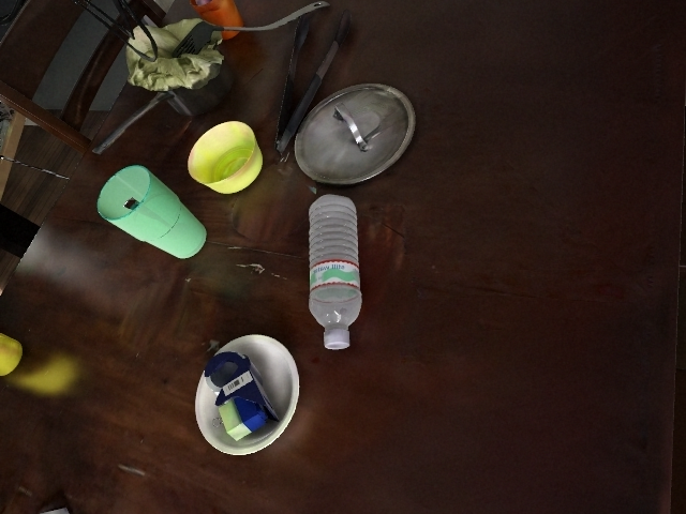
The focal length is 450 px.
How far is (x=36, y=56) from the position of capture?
88.3 centimetres

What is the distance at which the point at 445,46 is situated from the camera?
0.712m

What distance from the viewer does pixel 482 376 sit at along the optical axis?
487mm

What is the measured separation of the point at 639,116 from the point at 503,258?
249mm

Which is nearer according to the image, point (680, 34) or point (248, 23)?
point (680, 34)

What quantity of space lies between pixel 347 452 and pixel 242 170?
42.0cm

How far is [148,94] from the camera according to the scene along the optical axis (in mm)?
923

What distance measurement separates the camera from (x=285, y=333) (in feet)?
1.926

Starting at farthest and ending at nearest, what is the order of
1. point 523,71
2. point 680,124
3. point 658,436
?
point 523,71, point 680,124, point 658,436

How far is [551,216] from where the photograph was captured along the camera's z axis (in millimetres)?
538

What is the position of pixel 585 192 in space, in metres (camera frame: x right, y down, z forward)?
(0.289, -0.077, 0.538)

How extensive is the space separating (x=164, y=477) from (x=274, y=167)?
0.459 meters

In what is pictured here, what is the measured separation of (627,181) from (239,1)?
838 mm

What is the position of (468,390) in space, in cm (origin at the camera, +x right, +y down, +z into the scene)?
(13.5, 14.3, 48.6)

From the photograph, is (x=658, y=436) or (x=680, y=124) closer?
(x=658, y=436)

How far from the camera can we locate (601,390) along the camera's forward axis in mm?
446

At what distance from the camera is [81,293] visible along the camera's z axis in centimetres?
74.0
